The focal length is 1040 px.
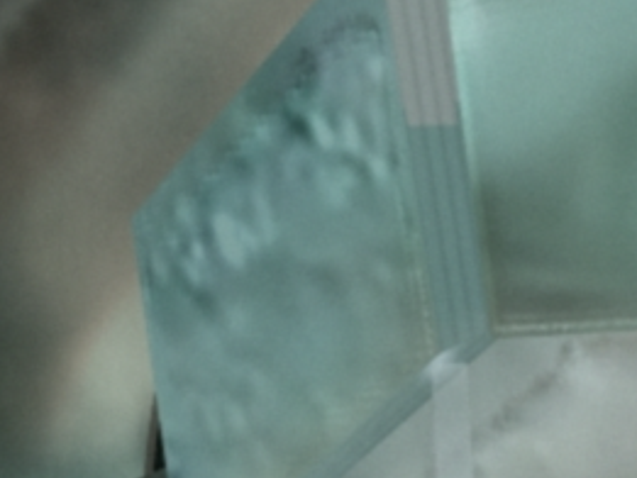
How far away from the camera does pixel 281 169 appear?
13.8 cm

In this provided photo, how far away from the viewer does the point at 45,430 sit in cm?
17.8

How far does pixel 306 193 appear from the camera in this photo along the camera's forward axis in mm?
137

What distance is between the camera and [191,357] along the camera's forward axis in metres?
0.150

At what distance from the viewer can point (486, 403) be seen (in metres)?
0.165

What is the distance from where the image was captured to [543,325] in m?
0.123

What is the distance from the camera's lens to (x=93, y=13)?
0.127 m

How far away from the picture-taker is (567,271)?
121mm

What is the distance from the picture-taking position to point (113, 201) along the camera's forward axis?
0.163 m
